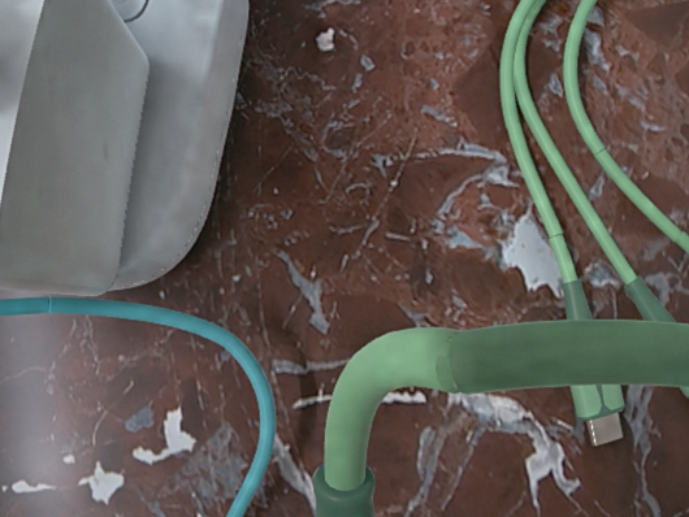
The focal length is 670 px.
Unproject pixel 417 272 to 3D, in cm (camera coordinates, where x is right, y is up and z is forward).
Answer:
(1.8, -0.3, 16.3)

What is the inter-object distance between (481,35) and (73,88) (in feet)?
0.36

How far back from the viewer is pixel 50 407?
163mm

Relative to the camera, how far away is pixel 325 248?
0.540 ft

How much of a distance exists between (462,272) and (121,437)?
3.75 inches

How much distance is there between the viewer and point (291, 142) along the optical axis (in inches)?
6.63

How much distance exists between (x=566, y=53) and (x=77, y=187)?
121 mm

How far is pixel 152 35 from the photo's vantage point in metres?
0.14

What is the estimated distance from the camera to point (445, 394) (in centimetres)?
15.9

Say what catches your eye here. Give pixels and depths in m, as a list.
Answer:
- white plug [20, 195]: 0.086 m

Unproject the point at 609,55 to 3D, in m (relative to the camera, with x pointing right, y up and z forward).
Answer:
(0.070, 0.057, 0.169)

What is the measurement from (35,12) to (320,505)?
7.4 centimetres

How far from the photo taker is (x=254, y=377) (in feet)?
0.48

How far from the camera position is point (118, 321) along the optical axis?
0.17 metres

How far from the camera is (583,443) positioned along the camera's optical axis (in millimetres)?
156

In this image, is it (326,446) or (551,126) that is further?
(551,126)
